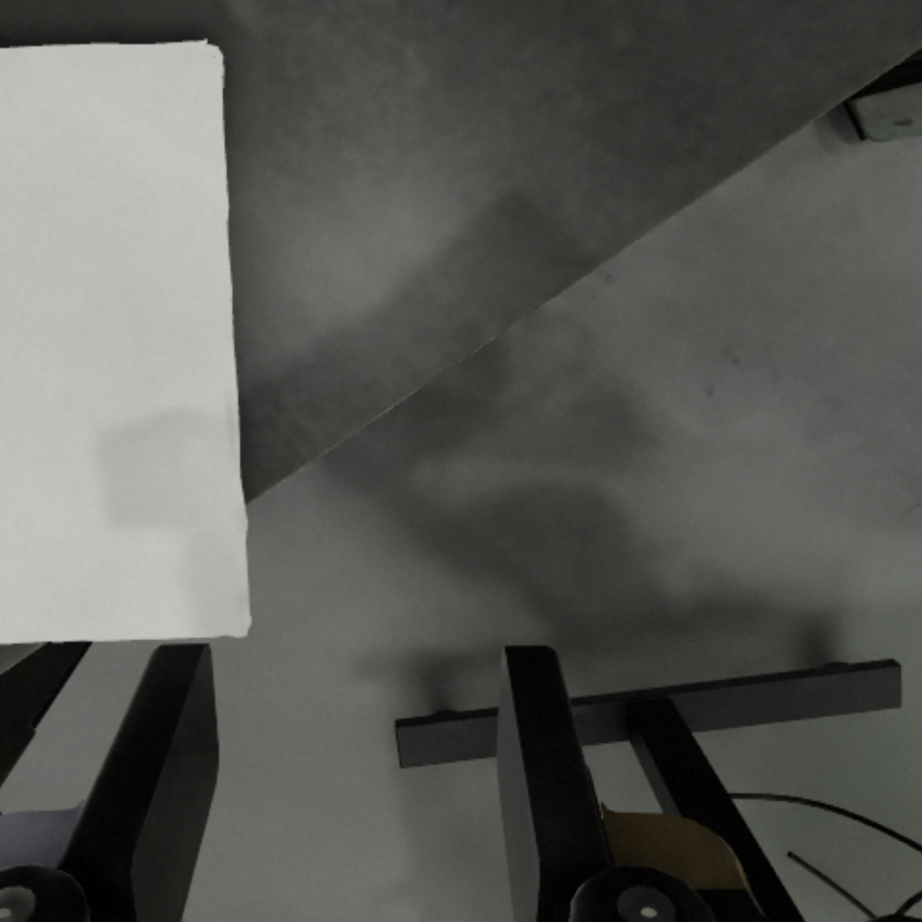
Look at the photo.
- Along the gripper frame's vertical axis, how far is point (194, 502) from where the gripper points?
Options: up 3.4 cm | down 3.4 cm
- down 3.4 cm
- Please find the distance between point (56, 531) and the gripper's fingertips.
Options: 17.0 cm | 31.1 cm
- 17.0 cm
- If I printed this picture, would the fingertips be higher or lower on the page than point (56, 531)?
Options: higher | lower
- lower
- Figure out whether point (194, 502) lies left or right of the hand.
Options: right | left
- left
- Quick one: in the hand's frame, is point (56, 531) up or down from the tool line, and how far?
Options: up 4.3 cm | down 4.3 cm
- down 4.3 cm
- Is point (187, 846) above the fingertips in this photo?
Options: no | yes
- no
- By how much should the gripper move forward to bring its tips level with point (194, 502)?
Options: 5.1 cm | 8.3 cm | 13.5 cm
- 13.5 cm
